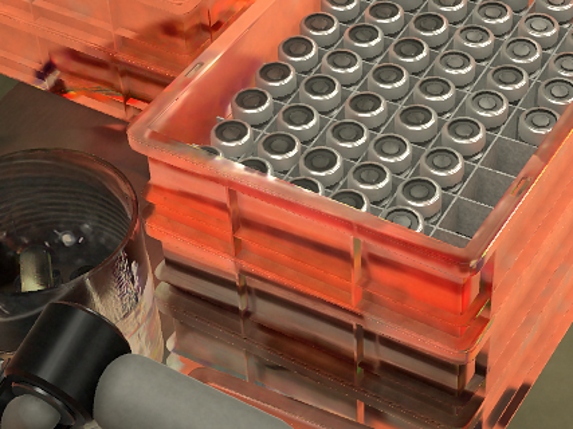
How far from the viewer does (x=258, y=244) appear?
3.721 ft

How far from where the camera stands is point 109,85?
1.585 metres

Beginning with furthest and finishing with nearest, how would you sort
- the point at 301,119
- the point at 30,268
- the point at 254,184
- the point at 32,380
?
1. the point at 30,268
2. the point at 301,119
3. the point at 254,184
4. the point at 32,380

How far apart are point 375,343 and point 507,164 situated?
190mm

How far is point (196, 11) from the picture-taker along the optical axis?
146.9 centimetres

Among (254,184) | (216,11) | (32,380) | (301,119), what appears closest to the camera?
(32,380)

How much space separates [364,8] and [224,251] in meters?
0.303

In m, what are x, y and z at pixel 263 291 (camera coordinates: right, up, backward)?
(-0.019, -0.063, -1.189)

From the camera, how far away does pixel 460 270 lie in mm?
1018

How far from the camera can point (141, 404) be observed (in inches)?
34.79

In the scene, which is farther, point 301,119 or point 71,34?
point 71,34

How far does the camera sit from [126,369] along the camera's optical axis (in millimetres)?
893

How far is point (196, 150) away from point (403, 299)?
195 mm

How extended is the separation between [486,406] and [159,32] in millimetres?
546

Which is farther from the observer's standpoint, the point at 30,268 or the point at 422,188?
the point at 30,268

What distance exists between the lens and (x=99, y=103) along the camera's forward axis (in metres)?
1.611

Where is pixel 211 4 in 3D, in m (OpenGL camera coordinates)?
(-0.077, 0.216, -1.490)

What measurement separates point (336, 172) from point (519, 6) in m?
0.281

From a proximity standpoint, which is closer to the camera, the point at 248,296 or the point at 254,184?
the point at 254,184

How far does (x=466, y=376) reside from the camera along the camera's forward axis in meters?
1.135

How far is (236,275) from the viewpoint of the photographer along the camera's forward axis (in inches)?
46.30

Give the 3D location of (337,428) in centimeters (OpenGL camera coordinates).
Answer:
(4.0, -17.0, -114.7)

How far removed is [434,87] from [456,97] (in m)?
0.029
